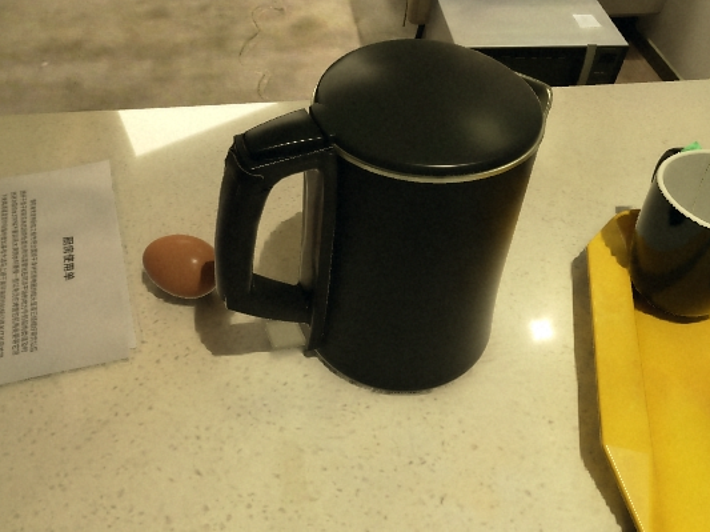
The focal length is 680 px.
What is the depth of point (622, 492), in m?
0.39
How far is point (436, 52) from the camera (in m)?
0.38
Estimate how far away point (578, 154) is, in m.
0.63
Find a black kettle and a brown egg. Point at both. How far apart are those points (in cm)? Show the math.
Black kettle: at (386, 112), depth: about 34.5 cm
Brown egg: at (188, 272), depth: about 47.3 cm
Gap in the image plane: about 14.9 cm
Depth gap = 47.3 - 34.5 = 12.8 cm
Total distance = sqrt(gap in the image plane^2 + depth gap^2) = sqrt(14.9^2 + 12.8^2) = 19.6 cm
